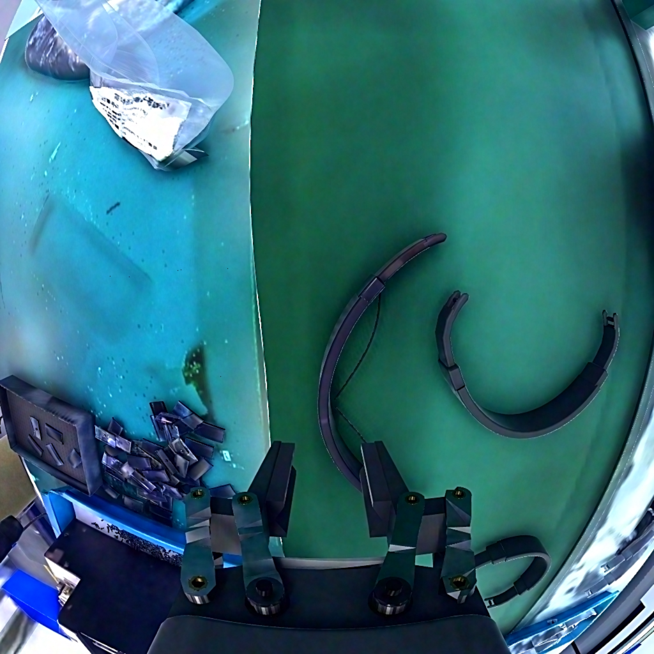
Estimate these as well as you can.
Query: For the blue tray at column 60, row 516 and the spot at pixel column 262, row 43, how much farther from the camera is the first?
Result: 79 millimeters.
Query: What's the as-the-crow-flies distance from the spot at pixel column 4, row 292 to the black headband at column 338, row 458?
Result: Around 395 millimeters.
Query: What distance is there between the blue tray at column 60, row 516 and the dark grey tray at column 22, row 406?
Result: My estimate is 155 millimeters.
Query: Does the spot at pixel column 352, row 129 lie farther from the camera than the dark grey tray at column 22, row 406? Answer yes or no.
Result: no
